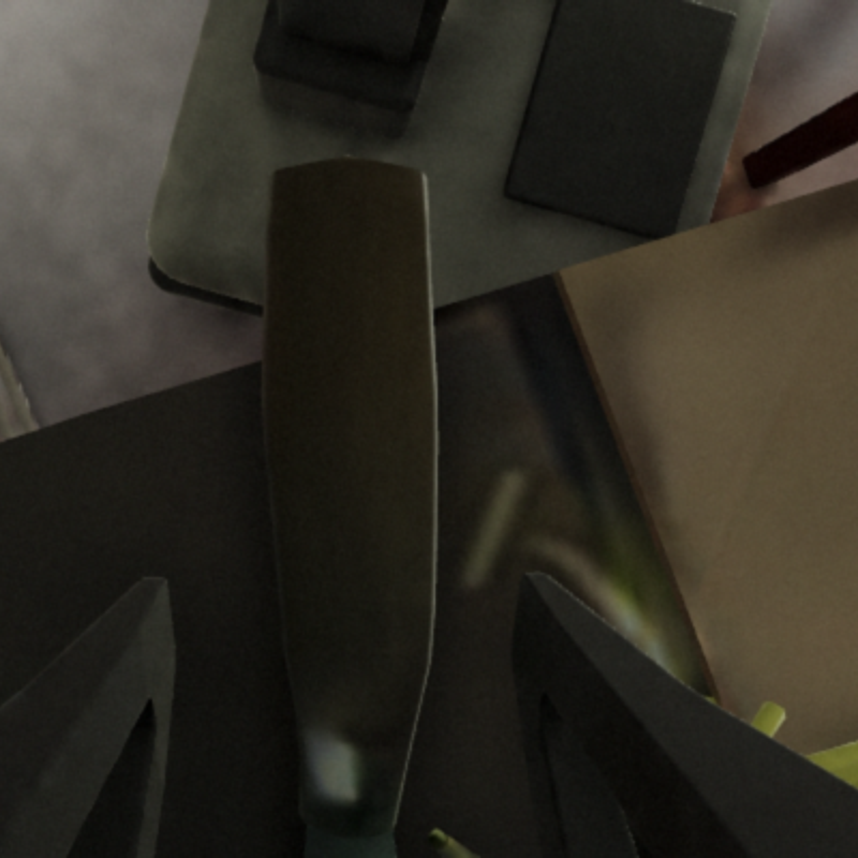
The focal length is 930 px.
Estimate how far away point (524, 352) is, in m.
0.15
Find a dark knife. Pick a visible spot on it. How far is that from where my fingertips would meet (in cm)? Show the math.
Where the fingertips would meet: pixel (343, 612), depth ≈ 11.7 cm
Dark knife: pixel (344, 515), depth ≈ 13.1 cm
Ahead = object depth - fingertip depth = 13.1 - 11.7 = 1.4 cm
Right of the fingertips ≈ 0.0 cm
Down from the fingertips ≈ -1.1 cm
Distance = √(ahead² + right² + down²) = √(1.4² + 0.0² + (-1.1)²) = 1.8 cm
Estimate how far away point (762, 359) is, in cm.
13.9
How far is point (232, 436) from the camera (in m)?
0.15
